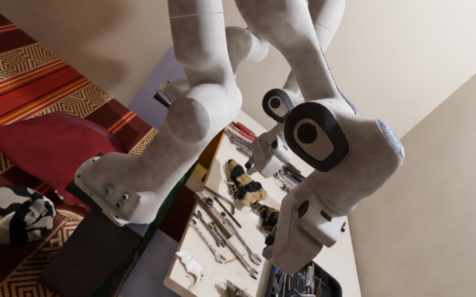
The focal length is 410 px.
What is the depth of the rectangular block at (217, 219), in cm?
121.5
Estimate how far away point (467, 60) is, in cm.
176.7
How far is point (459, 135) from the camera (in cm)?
160.2
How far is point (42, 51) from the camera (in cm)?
187.2
